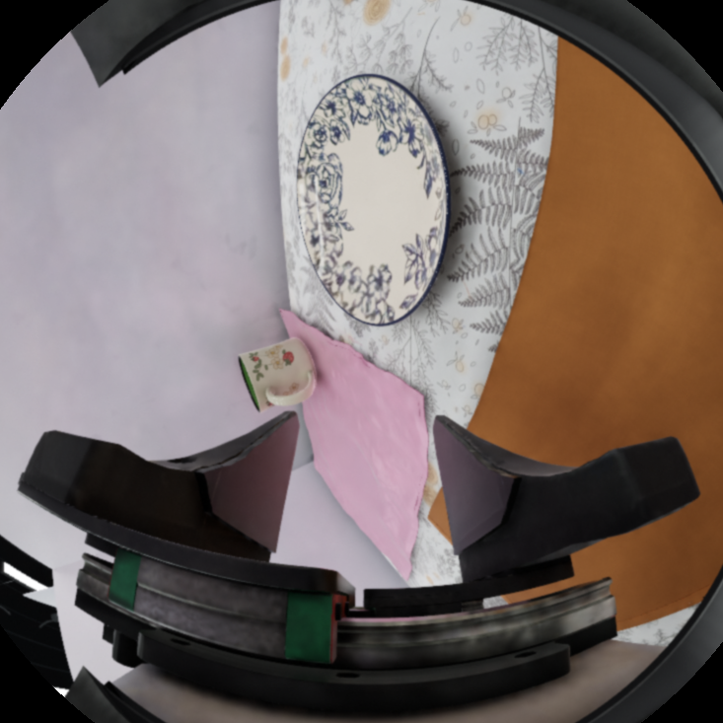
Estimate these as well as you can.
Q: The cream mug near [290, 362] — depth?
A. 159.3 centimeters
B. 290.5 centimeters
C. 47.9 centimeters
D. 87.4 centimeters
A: C
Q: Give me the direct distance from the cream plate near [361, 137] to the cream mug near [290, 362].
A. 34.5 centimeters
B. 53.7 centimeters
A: A
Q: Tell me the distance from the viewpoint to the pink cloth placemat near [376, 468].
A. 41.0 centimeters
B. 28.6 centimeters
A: A
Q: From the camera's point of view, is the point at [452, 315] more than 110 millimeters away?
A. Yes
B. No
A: A
